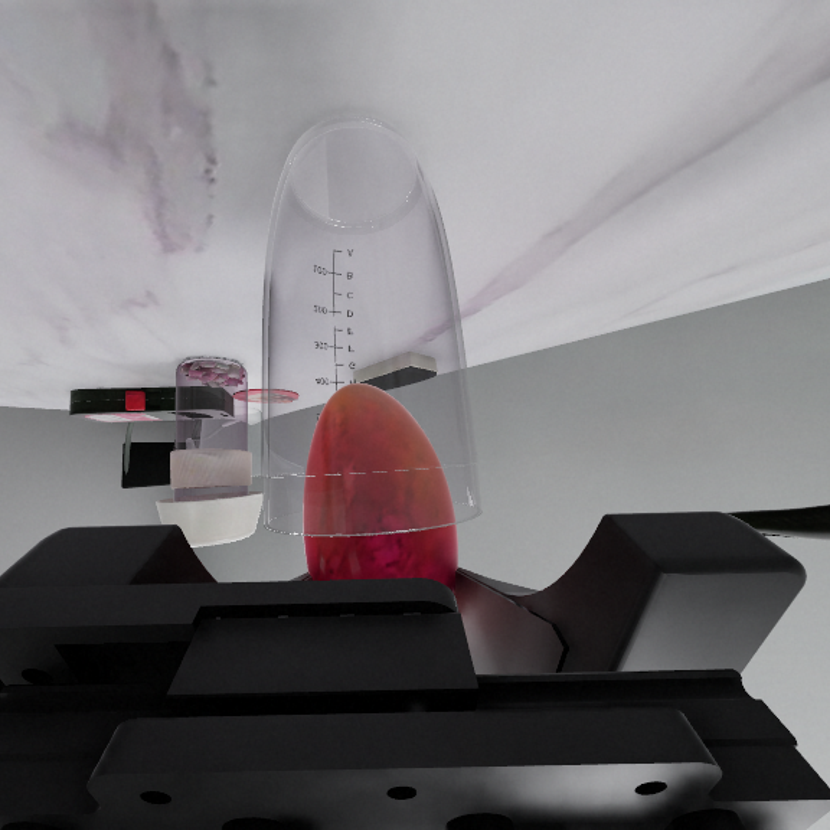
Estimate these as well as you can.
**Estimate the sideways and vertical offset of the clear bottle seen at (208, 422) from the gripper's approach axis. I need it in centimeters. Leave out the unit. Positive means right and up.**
(-18.8, -4.1)

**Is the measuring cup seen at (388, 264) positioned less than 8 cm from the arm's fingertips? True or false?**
false

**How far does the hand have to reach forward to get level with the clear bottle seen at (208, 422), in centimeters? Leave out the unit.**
23.5

